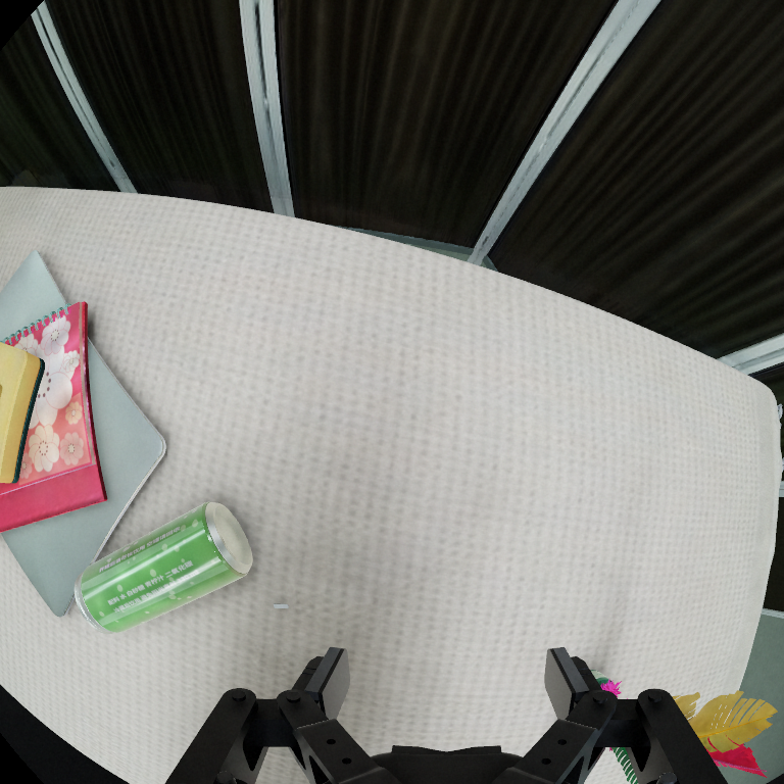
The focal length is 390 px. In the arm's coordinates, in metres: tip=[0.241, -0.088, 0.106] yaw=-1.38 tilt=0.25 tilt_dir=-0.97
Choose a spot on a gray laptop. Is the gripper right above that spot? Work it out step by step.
Gray laptop: pixel (128, 464)
Where the gripper would land: (408, 586)
Gap right in the image ≈ -0.222 m
Gap up in the image ≈ 0.081 m
Image right, in the arm's axes = (cos(yaw), sin(yaw)) = (cos(-1.38), sin(-1.38)) = (0.190, -0.982)
Image up, in the arm's axes = (-sin(yaw), cos(yaw)) = (0.982, 0.190)
Move = gap right * image right + gap up * image up = -0.222 * (0.190, -0.982) + 0.081 * (0.982, 0.190) = (0.037, 0.233) m
Goal = tip + move = (0.241, -0.088) + (0.037, 0.233) = (0.278, 0.145) m
Length of the move = sqrt(0.037^2 + 0.233^2) = 0.236 m
Lined up (within 0.02 m)? 0.236 >= 0.02, so no
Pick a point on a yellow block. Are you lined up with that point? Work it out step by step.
Yellow block: pixel (16, 393)
Where the gripper would land: (408, 586)
Gap right in the image ≈ -0.332 m
Gap up in the image ≈ 0.122 m
Image right, in the arm's axes = (cos(yaw), sin(yaw)) = (cos(-1.38), sin(-1.38)) = (0.190, -0.982)
Image up, in the arm's axes = (-sin(yaw), cos(yaw)) = (0.982, 0.190)
Move = gap right * image right + gap up * image up = -0.332 * (0.190, -0.982) + 0.122 * (0.982, 0.190) = (0.057, 0.349) m
Goal = tip + move = (0.241, -0.088) + (0.057, 0.349) = (0.298, 0.261) m
Length of the move = sqrt(0.057^2 + 0.349^2) = 0.354 m
Lined up (within 0.02 m)? 0.354 >= 0.02, so no
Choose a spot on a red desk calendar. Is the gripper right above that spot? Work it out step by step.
Red desk calendar: pixel (52, 479)
Where the gripper would land: (408, 586)
Gap right in the image ≈ -0.303 m
Gap up in the image ≈ 0.059 m
Image right, in the arm's axes = (cos(yaw), sin(yaw)) = (cos(-1.38), sin(-1.38)) = (0.190, -0.982)
Image up, in the arm's axes = (-sin(yaw), cos(yaw)) = (0.982, 0.190)
Move = gap right * image right + gap up * image up = -0.303 * (0.190, -0.982) + 0.059 * (0.982, 0.190) = (0.000, 0.309) m
Goal = tip + move = (0.241, -0.088) + (0.000, 0.309) = (0.241, 0.221) m
Length of the move = sqrt(0.000^2 + 0.309^2) = 0.309 m
Lined up (within 0.02 m)? 0.309 >= 0.02, so no
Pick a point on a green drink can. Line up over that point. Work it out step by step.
Green drink can: pixel (226, 554)
Where the gripper would land: (408, 586)
Gap right in the image ≈ -0.120 m
Gap up in the image ≈ 0.031 m
Image right, in the arm's axes = (cos(yaw), sin(yaw)) = (cos(-1.38), sin(-1.38)) = (0.190, -0.982)
Image up, in the arm's axes = (-sin(yaw), cos(yaw)) = (0.982, 0.190)
Move = gap right * image right + gap up * image up = -0.120 * (0.190, -0.982) + 0.031 * (0.982, 0.190) = (0.008, 0.124) m
Goal = tip + move = (0.241, -0.088) + (0.008, 0.124) = (0.249, 0.036) m
Length of the move = sqrt(0.008^2 + 0.124^2) = 0.124 m
Lined up before the move (within 0.02 m)? 0.124 >= 0.02, so no
